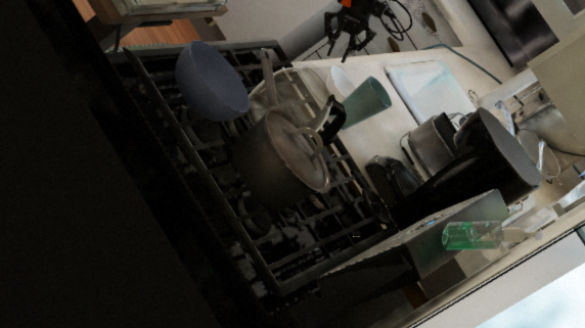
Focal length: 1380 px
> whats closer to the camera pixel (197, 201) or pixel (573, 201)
pixel (197, 201)
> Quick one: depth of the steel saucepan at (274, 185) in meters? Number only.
2.58
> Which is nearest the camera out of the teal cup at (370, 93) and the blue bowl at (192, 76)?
blue bowl
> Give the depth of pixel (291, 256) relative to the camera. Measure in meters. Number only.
2.59
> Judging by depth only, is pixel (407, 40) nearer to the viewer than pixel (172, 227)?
No.
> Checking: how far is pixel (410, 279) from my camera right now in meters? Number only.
2.36
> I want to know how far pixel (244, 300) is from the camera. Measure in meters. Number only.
2.37
